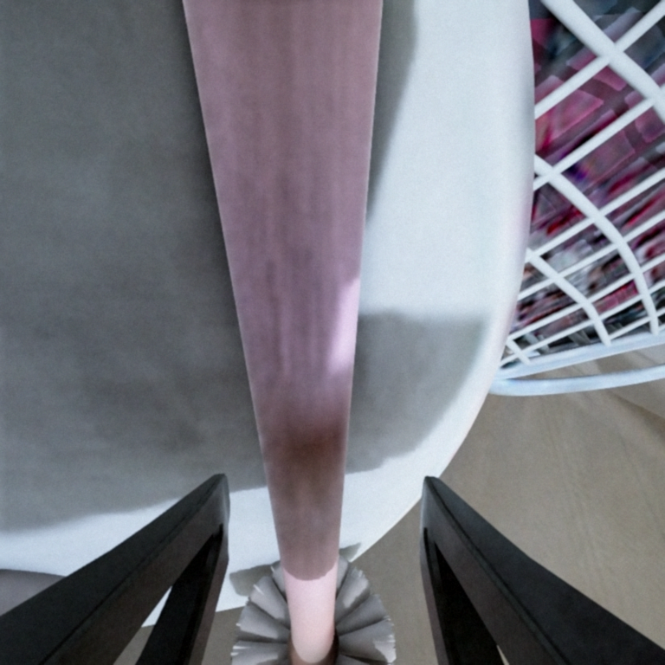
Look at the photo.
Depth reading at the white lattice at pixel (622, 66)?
12.2 centimetres

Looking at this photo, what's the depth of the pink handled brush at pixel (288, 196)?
3.5 centimetres

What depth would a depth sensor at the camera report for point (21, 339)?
6.2 centimetres

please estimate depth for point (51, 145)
4.4 centimetres

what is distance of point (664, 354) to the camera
44.0 centimetres

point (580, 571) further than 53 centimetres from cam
no

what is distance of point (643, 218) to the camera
19.9 centimetres

